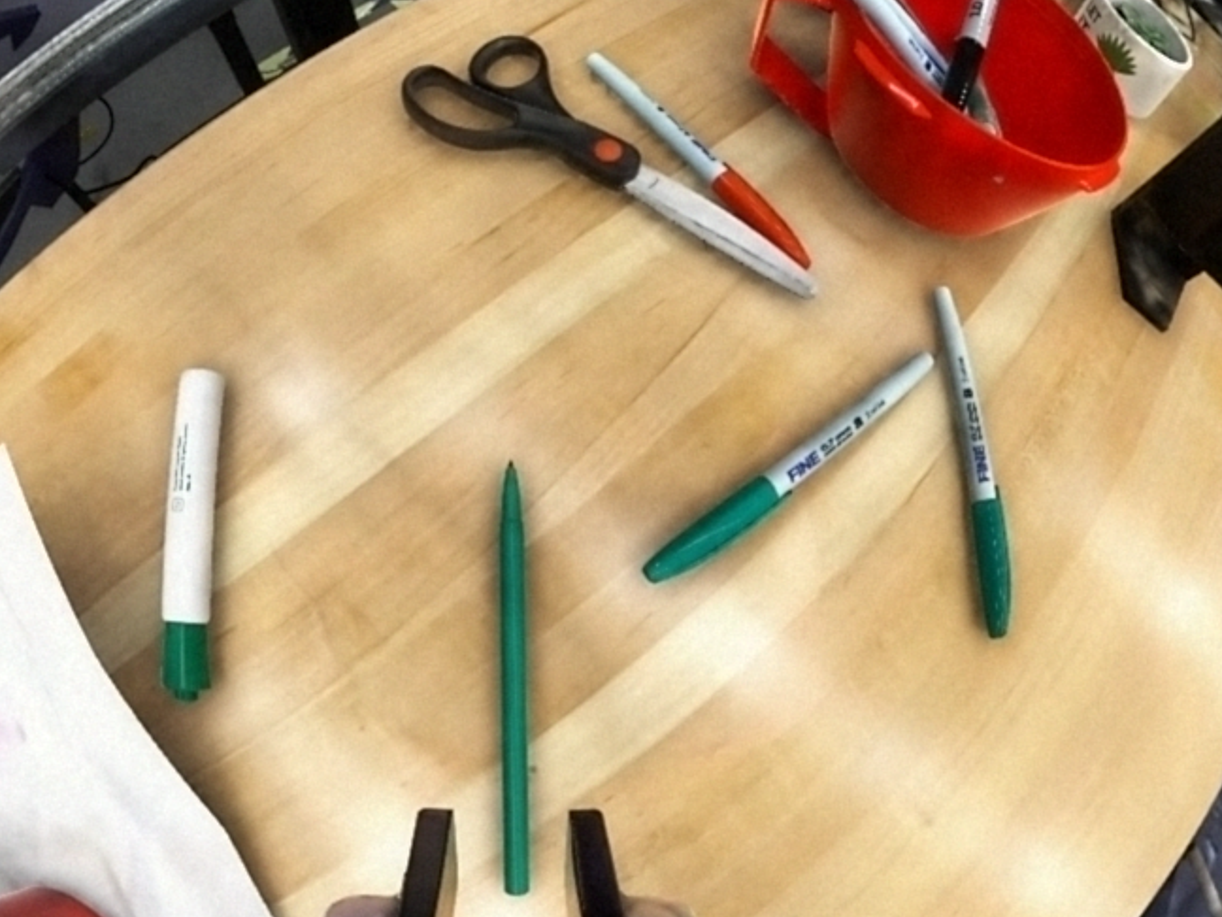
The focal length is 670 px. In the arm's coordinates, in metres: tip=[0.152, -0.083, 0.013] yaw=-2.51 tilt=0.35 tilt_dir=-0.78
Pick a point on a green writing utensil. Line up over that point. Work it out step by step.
Green writing utensil: pixel (511, 708)
Where the gripper would land: (524, 766)
Error right in the picture ~ -0.004 m
Error up in the picture ~ 0.019 m
Picture right, in the arm's axes = (cos(yaw), sin(yaw)) = (cos(-2.51), sin(-2.51)) = (-0.807, -0.590)
Picture up, in the arm's axes = (-sin(yaw), cos(yaw)) = (0.590, -0.807)
Move = error right * picture right + error up * picture up = -0.004 * (-0.807, -0.590) + 0.019 * (0.590, -0.807) = (0.014, -0.013) m
New position = tip + move = (0.152, -0.083) + (0.014, -0.013) = (0.166, -0.096) m
Distance to move = sqrt(0.014**2 + (-0.013)**2) = 0.019 m
Lined up before moving (within 0.02 m)? 0.019 < 0.02, so yes
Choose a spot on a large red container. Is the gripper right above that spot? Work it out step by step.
Large red container: pixel (887, 104)
Where the gripper would land: (524, 766)
Error right in the picture ~ 0.133 m
Error up in the picture ~ 0.210 m
Picture right, in the arm's axes = (cos(yaw), sin(yaw)) = (cos(-2.51), sin(-2.51)) = (-0.807, -0.590)
Picture up, in the arm's axes = (-sin(yaw), cos(yaw)) = (0.590, -0.807)
Move = error right * picture right + error up * picture up = 0.133 * (-0.807, -0.590) + 0.210 * (0.590, -0.807) = (0.017, -0.248) m
New position = tip + move = (0.152, -0.083) + (0.017, -0.248) = (0.169, -0.331) m
Distance to move = sqrt(0.017**2 + (-0.248)**2) = 0.249 m
Lined up (within 0.02 m)? 0.249 >= 0.02, so no
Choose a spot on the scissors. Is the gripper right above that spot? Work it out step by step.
Scissors: pixel (621, 159)
Where the gripper would land: (524, 766)
Error right in the picture ~ 0.039 m
Error up in the picture ~ 0.219 m
Picture right, in the arm's axes = (cos(yaw), sin(yaw)) = (cos(-2.51), sin(-2.51)) = (-0.807, -0.590)
Picture up, in the arm's axes = (-sin(yaw), cos(yaw)) = (0.590, -0.807)
Move = error right * picture right + error up * picture up = 0.039 * (-0.807, -0.590) + 0.219 * (0.590, -0.807) = (0.098, -0.200) m
New position = tip + move = (0.152, -0.083) + (0.098, -0.200) = (0.250, -0.283) m
Distance to move = sqrt(0.098**2 + (-0.200)**2) = 0.223 m
Lined up (within 0.02 m)? 0.223 >= 0.02, so no
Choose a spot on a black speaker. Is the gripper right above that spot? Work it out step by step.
Black speaker: pixel (1211, 187)
Where the gripper would land: (524, 766)
Error right in the picture ~ 0.301 m
Error up in the picture ~ 0.183 m
Picture right, in the arm's axes = (cos(yaw), sin(yaw)) = (cos(-2.51), sin(-2.51)) = (-0.807, -0.590)
Picture up, in the arm's axes = (-sin(yaw), cos(yaw)) = (0.590, -0.807)
Move = error right * picture right + error up * picture up = 0.301 * (-0.807, -0.590) + 0.183 * (0.590, -0.807) = (-0.135, -0.325) m
New position = tip + move = (0.152, -0.083) + (-0.135, -0.325) = (0.017, -0.408) m
Distance to move = sqrt((-0.135)**2 + (-0.325)**2) = 0.352 m
Lined up (within 0.02 m)? 0.352 >= 0.02, so no
